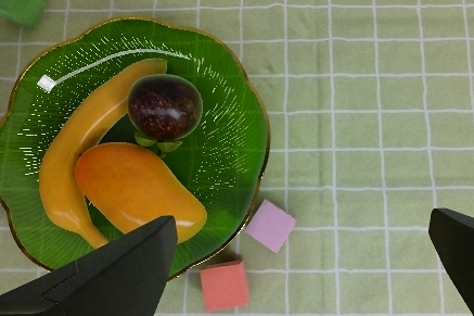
1. Depth of the orange yellow mango at (x=104, y=175) from the viewer?
256 millimeters
2. Could you figure out which of the pink block at (x=268, y=227) and the green block at (x=24, y=0) is farther away?
The green block
3. Is the dark purple mangosteen's width bigger than 30 millimeters?
Yes
4. Quick check: width of the red block at (x=215, y=285)?
40 millimeters
5. Measure the width of the pink block at (x=268, y=227) from the image.
33 millimeters
6. how far is the red block at (x=215, y=285) from the orange yellow mango at (x=104, y=175) in real life
126 millimeters
